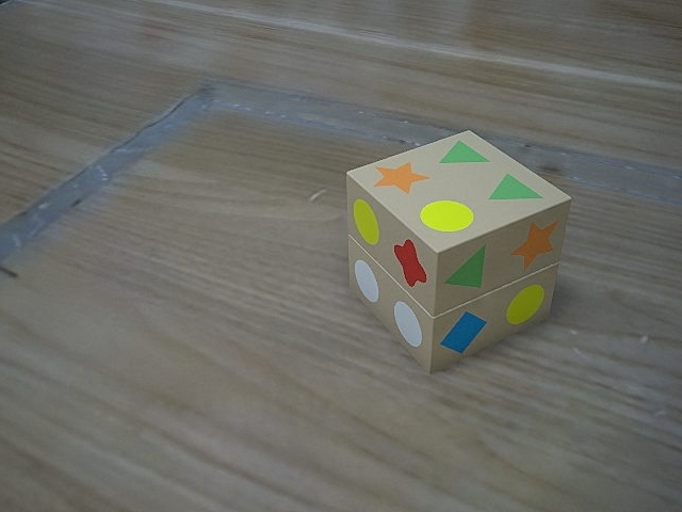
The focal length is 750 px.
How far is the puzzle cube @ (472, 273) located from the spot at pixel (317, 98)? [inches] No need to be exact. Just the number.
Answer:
8
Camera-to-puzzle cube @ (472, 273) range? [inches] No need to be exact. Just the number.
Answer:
9
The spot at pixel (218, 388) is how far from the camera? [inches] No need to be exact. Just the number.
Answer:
9
